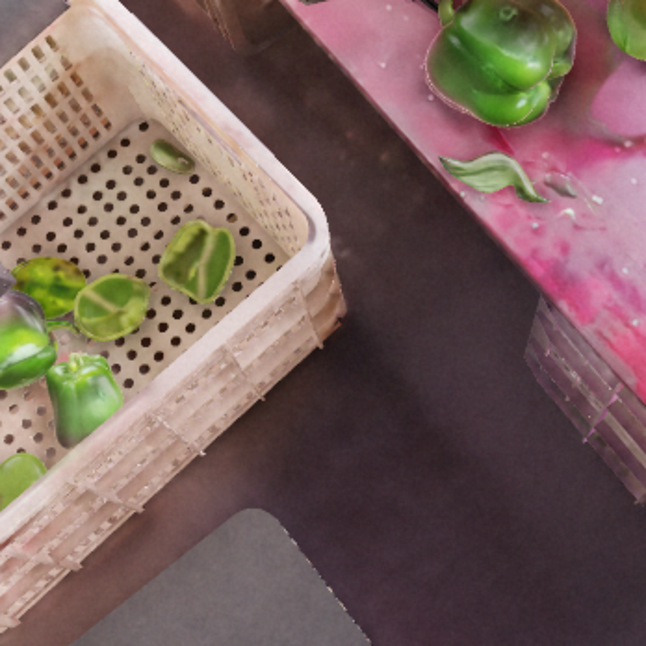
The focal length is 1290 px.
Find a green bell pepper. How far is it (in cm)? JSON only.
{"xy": [489, 78], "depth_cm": 93.9}
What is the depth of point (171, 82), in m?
1.13
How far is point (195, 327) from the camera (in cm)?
133.5
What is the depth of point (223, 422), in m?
1.29
